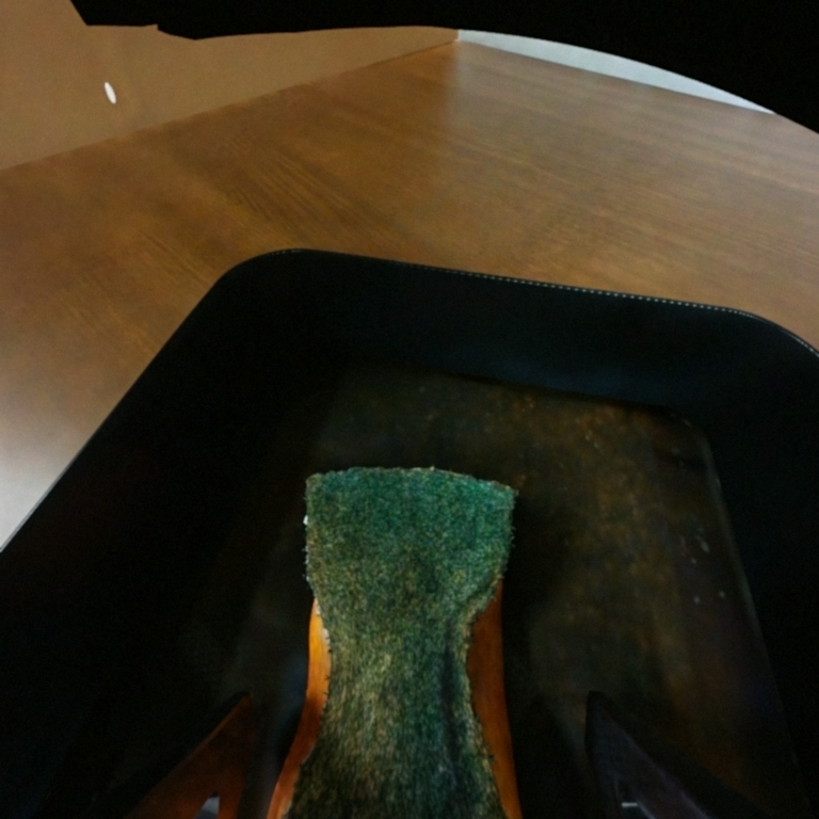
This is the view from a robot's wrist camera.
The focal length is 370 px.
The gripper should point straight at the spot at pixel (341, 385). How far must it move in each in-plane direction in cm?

Left: 2.9 centimetres, then up: 7.0 centimetres.

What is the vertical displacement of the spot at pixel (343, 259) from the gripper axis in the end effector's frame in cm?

Up: 11.5 centimetres.

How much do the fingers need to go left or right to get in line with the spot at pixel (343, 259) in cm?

Left: 2.5 centimetres.

